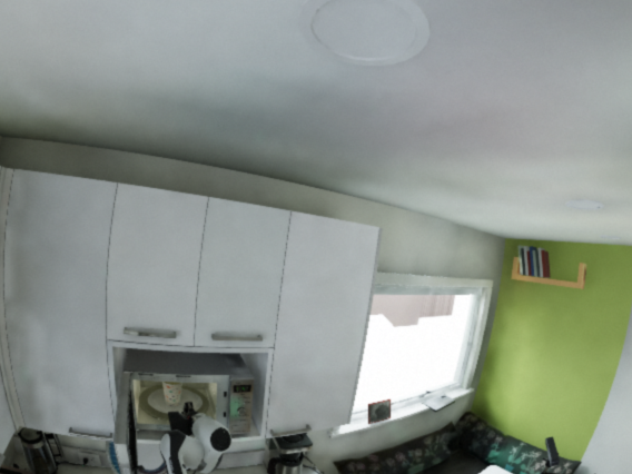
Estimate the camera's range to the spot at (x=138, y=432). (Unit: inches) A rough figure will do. 33
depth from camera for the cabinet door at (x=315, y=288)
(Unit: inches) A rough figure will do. 43
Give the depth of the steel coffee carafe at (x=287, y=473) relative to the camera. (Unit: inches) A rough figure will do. 47
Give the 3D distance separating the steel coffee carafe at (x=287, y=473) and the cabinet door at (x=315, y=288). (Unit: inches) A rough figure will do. 40
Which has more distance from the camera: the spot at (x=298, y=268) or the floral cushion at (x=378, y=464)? floral cushion at (x=378, y=464)
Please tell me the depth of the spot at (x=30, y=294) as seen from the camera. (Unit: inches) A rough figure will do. 25
